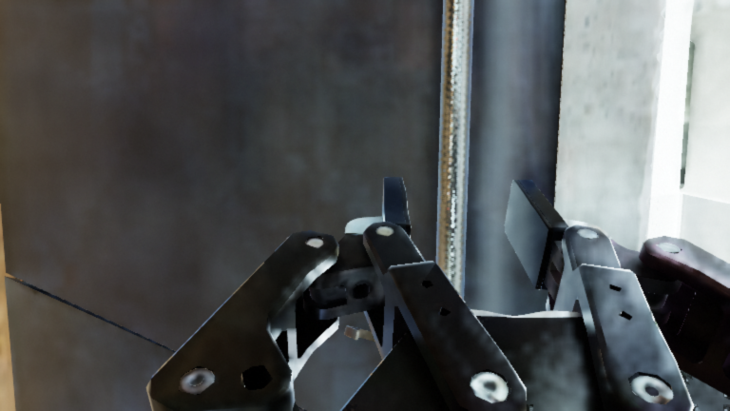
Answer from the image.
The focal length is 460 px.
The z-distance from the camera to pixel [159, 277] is 43.5 cm.
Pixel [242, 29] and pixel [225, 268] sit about 18.5 cm from each other.
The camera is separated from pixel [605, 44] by 19.0 cm.
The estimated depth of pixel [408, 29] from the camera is 25.8 cm.
